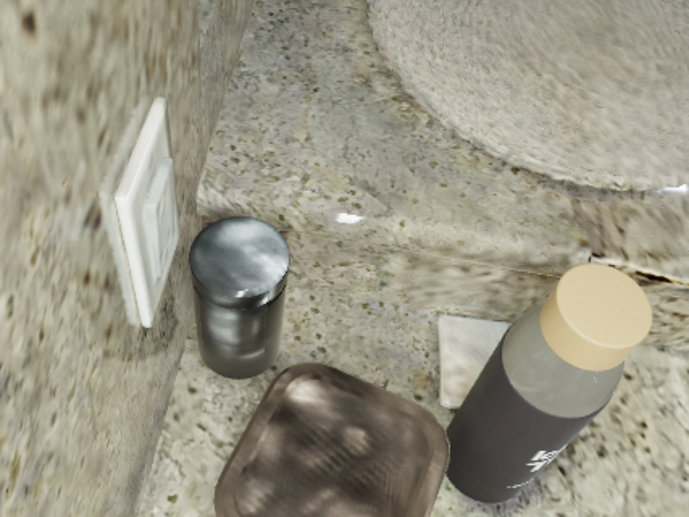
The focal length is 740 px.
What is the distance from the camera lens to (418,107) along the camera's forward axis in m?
0.609

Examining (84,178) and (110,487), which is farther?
(110,487)

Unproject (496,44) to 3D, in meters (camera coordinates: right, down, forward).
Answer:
(0.136, -0.192, 0.660)

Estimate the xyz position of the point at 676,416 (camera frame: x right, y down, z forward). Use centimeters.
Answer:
(27.5, 13.0, 60.6)

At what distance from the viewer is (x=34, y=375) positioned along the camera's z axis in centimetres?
27.5

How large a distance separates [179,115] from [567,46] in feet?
1.296

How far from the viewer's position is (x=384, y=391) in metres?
0.512

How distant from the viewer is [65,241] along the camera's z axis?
0.929ft

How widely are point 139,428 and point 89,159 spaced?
23.3 cm

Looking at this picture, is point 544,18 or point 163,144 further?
point 544,18

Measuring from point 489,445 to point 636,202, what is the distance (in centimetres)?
23.7

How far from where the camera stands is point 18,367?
0.258 meters

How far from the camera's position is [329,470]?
481 millimetres

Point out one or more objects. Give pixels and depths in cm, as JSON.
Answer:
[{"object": "dark bottle", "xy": [497, 416], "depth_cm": 44.7}]

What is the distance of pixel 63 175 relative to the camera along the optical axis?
0.887 ft

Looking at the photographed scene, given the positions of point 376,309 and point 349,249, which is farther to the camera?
point 376,309

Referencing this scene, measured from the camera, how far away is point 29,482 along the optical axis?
0.946 feet

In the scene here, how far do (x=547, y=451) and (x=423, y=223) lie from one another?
0.597 ft
